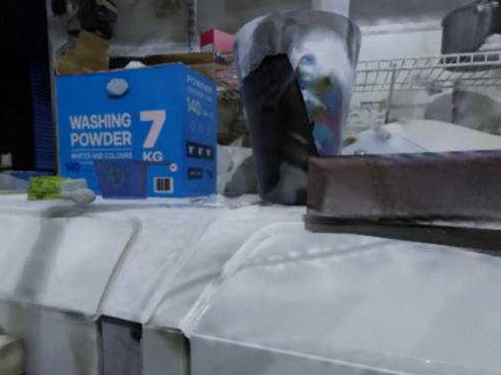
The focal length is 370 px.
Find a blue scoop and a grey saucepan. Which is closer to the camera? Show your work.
Blue scoop: pixel (117, 185), depth: about 61.8 cm
Grey saucepan: pixel (462, 26), depth: about 78.9 cm
Depths: 61.8 < 78.9
Closer to the camera: blue scoop
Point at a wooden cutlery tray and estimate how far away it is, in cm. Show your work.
Position in the image: (443, 196)
Edges: (437, 152), (437, 224)
Size in the image = 224 - 152 = 72 px
Physical size: about 6.1 cm
Distance = focal length * physical size / size in the image = 370 * 6.1 / 72 = 31.3 cm
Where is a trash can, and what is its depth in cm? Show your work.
Position in the image: (324, 48)
Edges: (268, 202), (302, 9)
Size in the image = sqrt((302 - 268)^2 + (202 - 9)^2) = 196 px
Physical size: about 25.7 cm
Distance = focal length * physical size / size in the image = 370 * 25.7 / 196 = 48.5 cm
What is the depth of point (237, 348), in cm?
29.6
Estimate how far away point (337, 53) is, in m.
0.493
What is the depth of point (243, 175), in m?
0.901
